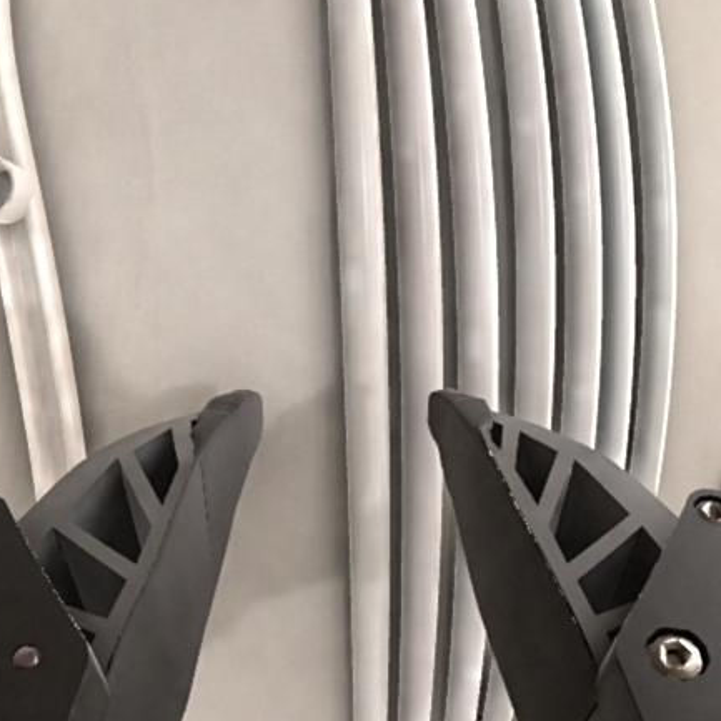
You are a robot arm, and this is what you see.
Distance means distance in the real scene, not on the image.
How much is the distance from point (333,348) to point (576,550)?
Around 9.6 centimeters

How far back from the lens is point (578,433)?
Around 17.6 centimeters

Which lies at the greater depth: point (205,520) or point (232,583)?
Point (232,583)

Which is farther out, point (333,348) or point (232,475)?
Point (333,348)

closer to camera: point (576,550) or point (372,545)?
Point (576,550)

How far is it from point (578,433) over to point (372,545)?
Around 7.6 centimeters

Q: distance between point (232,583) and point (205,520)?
Around 9.4 centimeters

